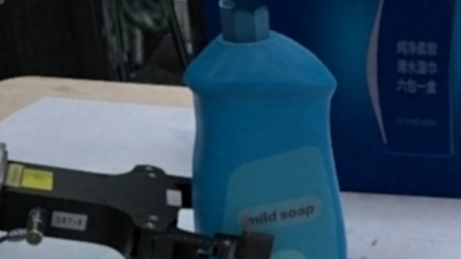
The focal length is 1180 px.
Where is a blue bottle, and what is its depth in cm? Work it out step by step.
Position in the image: (287, 90)
Edges: (192, 169), (333, 159)
Size in the image = sqrt((333 - 192)^2 + (169 - 159)^2) = 141 px
Real size ≈ 8.0 cm
Depth = focal length * real size / size in the image = 1180 * 8.0 / 141 = 67.0 cm
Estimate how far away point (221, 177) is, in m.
0.65
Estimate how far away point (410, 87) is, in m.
0.83
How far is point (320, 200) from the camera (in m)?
0.68
